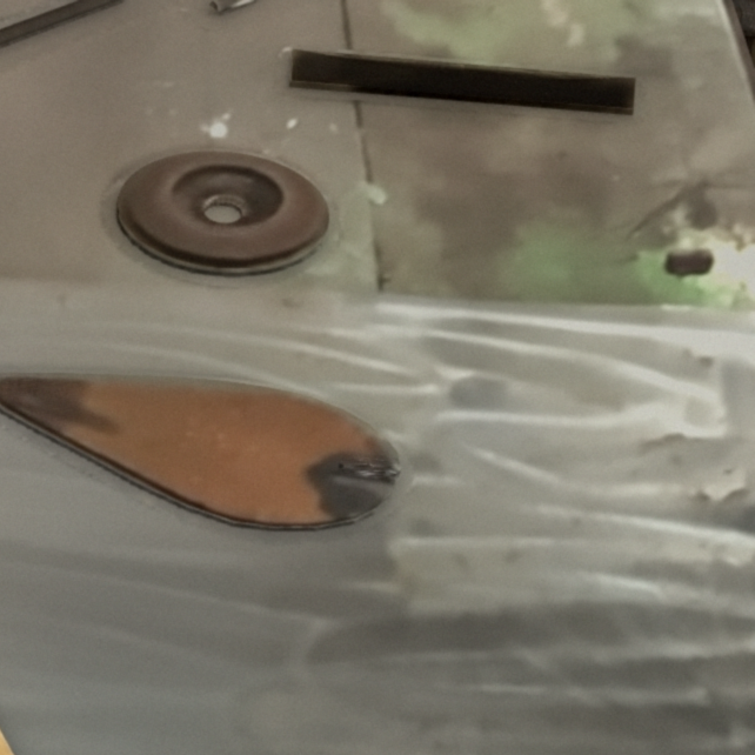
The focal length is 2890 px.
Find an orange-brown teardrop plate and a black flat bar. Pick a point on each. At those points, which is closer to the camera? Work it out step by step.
Orange-brown teardrop plate: pixel (159, 443), depth ≈ 158.0 cm
Black flat bar: pixel (389, 72), depth ≈ 189.6 cm
Depths: 158.0 < 189.6
Closer: orange-brown teardrop plate
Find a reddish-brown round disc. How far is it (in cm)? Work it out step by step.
Pixel: (176, 205)
Opposite edges: (117, 212), (328, 212)
Size in pixels = 328 − 117 = 211 px
Real size ≈ 13.0 cm
Distance from the camera = focal length × real size / size in pixels = 2890 × 13.0 / 211 = 178.1 cm
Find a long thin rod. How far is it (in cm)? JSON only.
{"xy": [75, 7], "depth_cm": 192.5}
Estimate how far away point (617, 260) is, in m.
1.755
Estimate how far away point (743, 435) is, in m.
1.628
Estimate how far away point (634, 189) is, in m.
1.817
